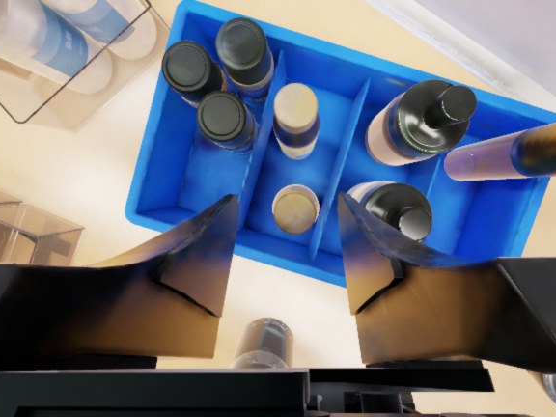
Q1. Which is at less depth: the surface at (233, 325) or the pinkish-purple bottle at pixel (498, 152)? Answer in JSON.
A1. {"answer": "pinkish-purple bottle at pixel (498, 152)"}

Q2. I'd like the distance from the camera to the surface at (171, 37). (Unit: inches) Answer in JSON.
A2. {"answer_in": 9.3}

Q3. Is the separation between the surface at (99, 17) and the camera under 20in? Answer in JSON.
A3. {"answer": true}

Q4. In the actual world, the pinkish-purple bottle at pixel (498, 152) is how far from the surface at (171, 37), in inches? Answer in JSON.
A4. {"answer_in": 11.3}

Q5. hey which is further back, the surface at (174, 95) or the surface at (265, 53)
Answer in JSON.
A5. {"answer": "surface at (174, 95)"}

Q6. How far is it from the surface at (358, 266) over to the surface at (174, 95), in inches? Answer in JSON.
A6. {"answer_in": 9.1}

Q7. Figure out whether the surface at (358, 266) or the surface at (307, 8) is nearer the camera. Answer in JSON.
A7. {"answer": "surface at (358, 266)"}

Q8. Any idea how far the surface at (307, 8) is from the surface at (265, 53), in inches? Answer in JSON.
A8. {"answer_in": 5.8}

